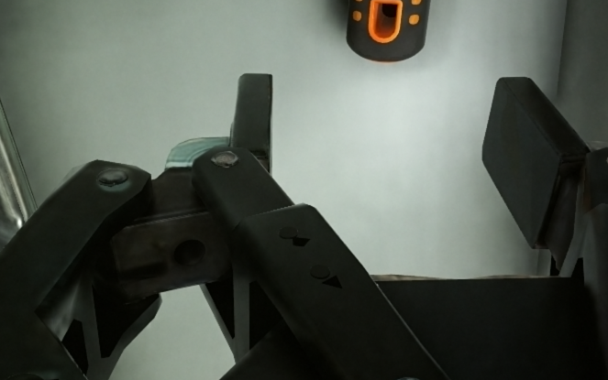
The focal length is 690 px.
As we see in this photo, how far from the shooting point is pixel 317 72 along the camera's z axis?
0.898ft

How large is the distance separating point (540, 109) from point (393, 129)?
146 millimetres

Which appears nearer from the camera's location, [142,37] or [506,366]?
[506,366]

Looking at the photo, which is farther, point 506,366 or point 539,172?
point 539,172

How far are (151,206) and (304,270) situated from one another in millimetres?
37

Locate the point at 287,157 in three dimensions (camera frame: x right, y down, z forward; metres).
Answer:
(-0.007, -0.014, 0.291)

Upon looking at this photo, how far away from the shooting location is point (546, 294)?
0.307 feet

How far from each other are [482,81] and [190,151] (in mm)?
181

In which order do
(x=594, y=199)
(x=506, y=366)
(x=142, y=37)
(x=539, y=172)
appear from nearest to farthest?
(x=506, y=366), (x=594, y=199), (x=539, y=172), (x=142, y=37)

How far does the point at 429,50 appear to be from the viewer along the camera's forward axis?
0.893 ft

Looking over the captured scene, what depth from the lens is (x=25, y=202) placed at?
189mm

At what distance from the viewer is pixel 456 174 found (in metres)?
0.300

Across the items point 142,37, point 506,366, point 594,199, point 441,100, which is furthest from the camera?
point 441,100

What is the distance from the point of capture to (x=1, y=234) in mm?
187

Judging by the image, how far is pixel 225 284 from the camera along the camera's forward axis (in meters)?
0.123

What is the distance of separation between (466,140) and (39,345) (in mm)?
239

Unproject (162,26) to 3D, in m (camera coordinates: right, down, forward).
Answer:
(-0.054, -0.062, 0.261)

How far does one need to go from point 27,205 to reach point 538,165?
0.135 meters

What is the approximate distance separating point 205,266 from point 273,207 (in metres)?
0.021

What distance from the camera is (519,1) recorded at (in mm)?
265

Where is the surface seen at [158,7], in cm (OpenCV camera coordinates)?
(-5.5, -6.8, 25.8)

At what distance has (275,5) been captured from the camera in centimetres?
26.0

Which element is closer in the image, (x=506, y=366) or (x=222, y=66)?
(x=506, y=366)
